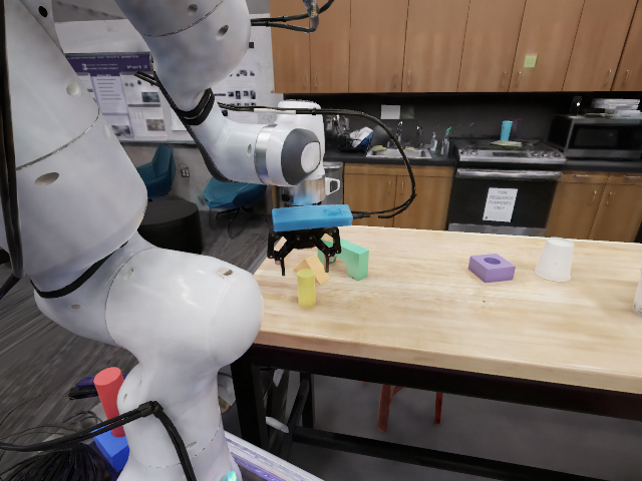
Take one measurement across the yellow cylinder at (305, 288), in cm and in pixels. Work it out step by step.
Actual size: about 8.6 cm
Edges: (305, 268), (305, 307)
Apparent size = 307 - 268 = 39 px
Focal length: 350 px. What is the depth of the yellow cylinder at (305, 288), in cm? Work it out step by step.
Depth = focal length * actual size / apparent size = 350 * 8.6 / 39 = 77.2 cm
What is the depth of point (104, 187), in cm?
25.2
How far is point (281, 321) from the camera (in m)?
0.733
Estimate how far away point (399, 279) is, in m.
0.883
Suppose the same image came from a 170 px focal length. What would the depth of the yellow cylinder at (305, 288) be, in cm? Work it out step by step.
Depth = focal length * actual size / apparent size = 170 * 8.6 / 39 = 37.5 cm
